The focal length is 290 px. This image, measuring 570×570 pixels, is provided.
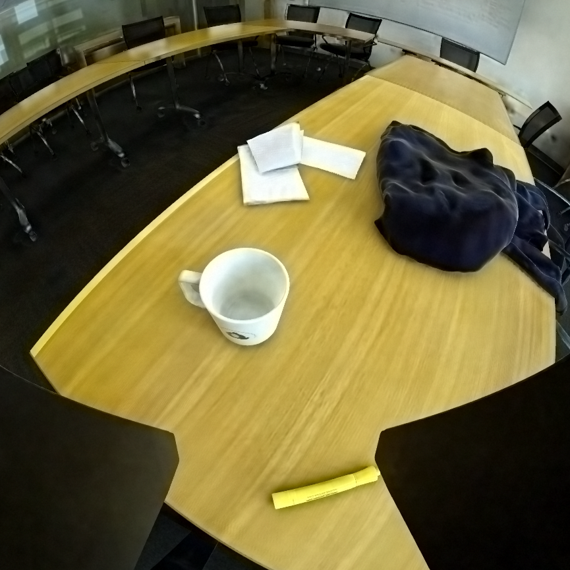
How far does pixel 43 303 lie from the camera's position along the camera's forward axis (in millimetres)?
1148

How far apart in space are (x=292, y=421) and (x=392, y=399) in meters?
0.127

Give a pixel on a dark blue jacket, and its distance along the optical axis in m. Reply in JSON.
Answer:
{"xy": [427, 220], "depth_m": 0.424}

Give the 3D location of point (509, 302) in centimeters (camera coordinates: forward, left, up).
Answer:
(41.9, -40.6, -2.9)

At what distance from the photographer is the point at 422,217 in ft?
1.400

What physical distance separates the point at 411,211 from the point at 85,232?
1.699 meters

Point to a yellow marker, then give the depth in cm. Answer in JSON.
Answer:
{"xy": [278, 499], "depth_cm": 24.5}

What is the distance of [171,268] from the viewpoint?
41.6 cm

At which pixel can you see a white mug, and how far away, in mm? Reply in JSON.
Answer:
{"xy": [238, 285], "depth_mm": 373}

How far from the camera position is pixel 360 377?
0.343 meters

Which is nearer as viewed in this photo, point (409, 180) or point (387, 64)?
point (409, 180)

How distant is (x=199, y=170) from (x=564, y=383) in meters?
1.964

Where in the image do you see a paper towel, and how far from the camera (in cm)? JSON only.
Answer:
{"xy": [266, 152], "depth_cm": 55.1}

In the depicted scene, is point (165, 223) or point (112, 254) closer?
point (165, 223)

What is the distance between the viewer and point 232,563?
26.09 inches

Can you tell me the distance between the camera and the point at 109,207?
1533 millimetres

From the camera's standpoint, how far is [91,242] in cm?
137.9

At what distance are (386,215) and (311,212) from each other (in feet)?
0.424

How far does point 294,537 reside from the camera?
234mm

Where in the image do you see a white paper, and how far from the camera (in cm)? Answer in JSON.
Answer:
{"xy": [326, 158], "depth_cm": 58.6}

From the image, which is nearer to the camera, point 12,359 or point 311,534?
point 311,534

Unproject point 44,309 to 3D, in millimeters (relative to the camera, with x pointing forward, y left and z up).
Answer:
(1131, 1222, -121)
